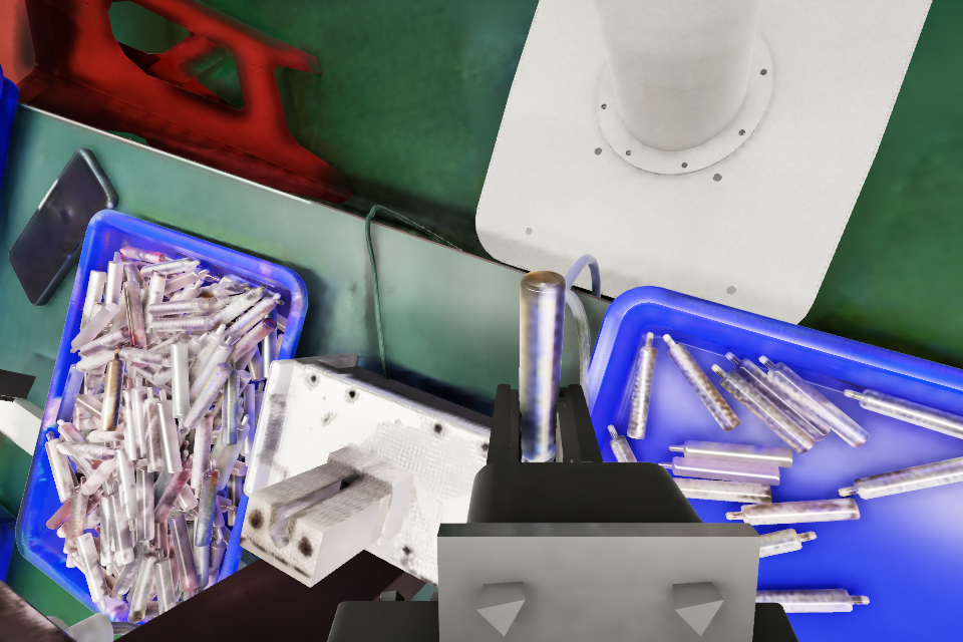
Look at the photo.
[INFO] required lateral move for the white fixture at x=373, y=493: Left.
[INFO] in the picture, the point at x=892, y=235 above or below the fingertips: Above.
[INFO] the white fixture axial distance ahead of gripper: 68 millimeters.
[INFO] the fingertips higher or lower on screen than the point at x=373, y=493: Higher.
